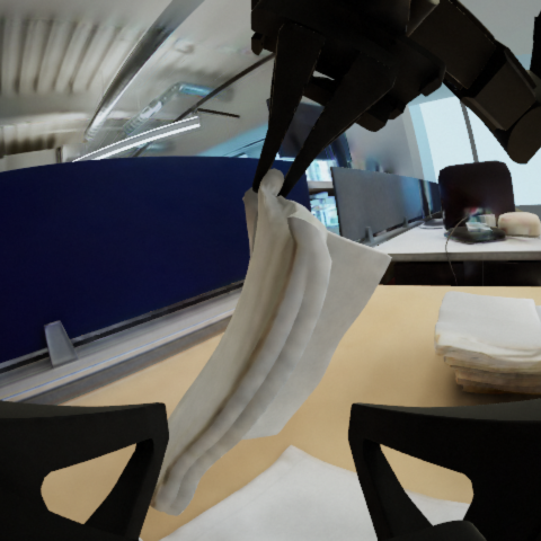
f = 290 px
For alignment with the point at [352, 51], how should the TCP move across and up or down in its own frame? Right 4.1 centimetres / up 14.6 centimetres.
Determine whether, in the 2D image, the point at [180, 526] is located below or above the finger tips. Below.
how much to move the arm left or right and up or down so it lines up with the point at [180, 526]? Left 6.1 centimetres / down 14.9 centimetres.
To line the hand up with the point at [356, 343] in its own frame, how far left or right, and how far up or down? Right 15.7 centimetres / down 6.8 centimetres.
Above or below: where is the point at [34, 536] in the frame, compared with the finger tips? Below.
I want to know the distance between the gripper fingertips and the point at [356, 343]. Roughly 39.7 centimetres.
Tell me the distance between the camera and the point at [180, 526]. Roughly 15.7 centimetres.
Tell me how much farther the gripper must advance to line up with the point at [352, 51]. Roughly 1.1 centimetres.
